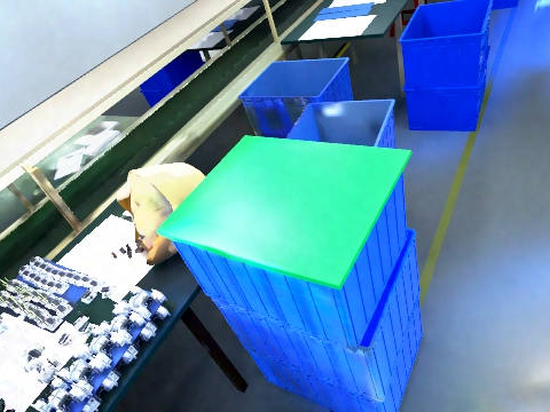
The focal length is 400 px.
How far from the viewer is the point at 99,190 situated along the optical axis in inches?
84.07

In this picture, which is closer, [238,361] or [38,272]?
[38,272]

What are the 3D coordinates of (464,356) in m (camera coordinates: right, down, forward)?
(0.816, 0.648, 1.707)

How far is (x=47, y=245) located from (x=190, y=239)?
1.111 meters

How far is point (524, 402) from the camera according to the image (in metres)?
1.521

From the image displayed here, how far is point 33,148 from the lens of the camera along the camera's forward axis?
1709 mm

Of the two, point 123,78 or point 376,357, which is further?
point 123,78

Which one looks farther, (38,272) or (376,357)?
(38,272)

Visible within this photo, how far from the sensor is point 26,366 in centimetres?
132.1

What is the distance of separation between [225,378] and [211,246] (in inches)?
44.21

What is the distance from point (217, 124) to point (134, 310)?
4.963ft

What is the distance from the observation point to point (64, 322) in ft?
4.869

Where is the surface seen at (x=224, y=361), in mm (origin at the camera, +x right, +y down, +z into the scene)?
(-215, 657, 1699)

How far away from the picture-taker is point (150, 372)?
210.2 cm

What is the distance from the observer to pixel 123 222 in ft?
6.063

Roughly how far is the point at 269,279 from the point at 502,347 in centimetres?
122.0

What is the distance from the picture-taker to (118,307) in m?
1.323
